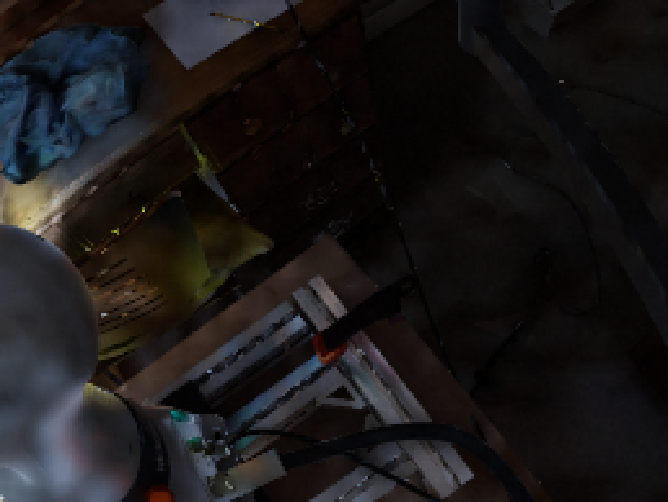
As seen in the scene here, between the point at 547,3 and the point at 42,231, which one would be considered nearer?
the point at 42,231

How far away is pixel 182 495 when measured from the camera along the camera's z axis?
0.428 metres

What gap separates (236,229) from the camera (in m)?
1.028

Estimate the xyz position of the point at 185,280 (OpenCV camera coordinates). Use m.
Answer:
(-0.251, 0.050, 0.917)

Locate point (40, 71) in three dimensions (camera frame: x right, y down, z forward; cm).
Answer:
(-46.5, -29.6, 77.7)

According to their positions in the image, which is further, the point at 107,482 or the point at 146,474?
the point at 146,474

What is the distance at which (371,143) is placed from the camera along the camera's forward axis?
3.955 ft

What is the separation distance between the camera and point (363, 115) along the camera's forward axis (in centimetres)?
111.3

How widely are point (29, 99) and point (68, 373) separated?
2.217ft

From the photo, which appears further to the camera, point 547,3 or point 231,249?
point 547,3

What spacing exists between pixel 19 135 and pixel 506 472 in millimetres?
773

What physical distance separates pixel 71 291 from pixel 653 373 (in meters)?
1.271

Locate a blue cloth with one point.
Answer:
(91, 91)

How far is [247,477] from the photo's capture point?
477mm

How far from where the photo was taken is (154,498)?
1.279 feet

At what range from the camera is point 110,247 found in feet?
2.187

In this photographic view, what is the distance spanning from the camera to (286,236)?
4.228ft

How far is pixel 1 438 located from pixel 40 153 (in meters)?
0.666
